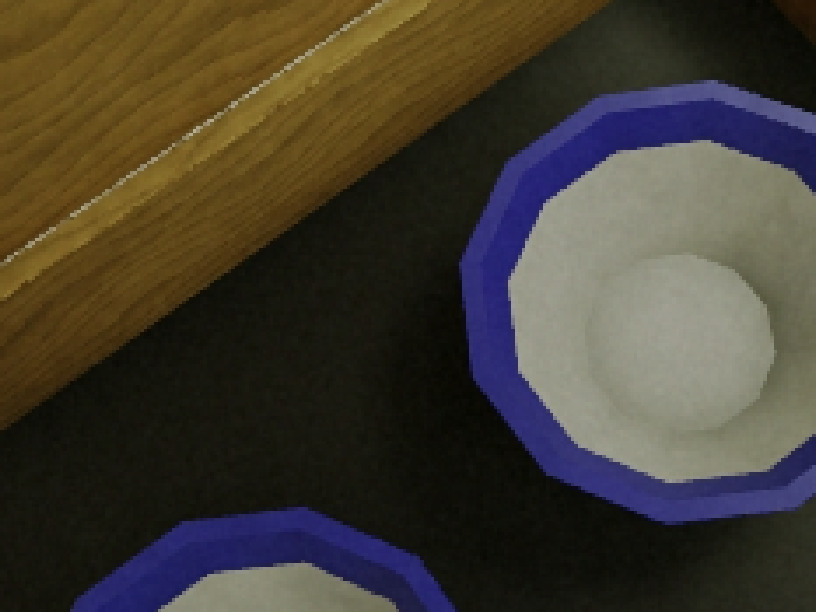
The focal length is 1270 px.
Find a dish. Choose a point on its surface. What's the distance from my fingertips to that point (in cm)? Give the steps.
Where the fingertips would meet: at (467, 418), depth ≈ 11.6 cm
Dish: at (649, 354), depth ≈ 25.8 cm
Forward = object depth - fingertip depth = 25.8 - 11.6 = 14.2 cm
Right of the fingertips ≈ 3.8 cm
Down from the fingertips ≈ -0.2 cm
Distance = sqrt(forward^2 + right^2 + down^2) = sqrt(14.2^2 + 3.8^2 + (-0.2)^2) = 14.7 cm
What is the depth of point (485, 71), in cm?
28.1
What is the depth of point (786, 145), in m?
0.239
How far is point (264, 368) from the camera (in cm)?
27.3
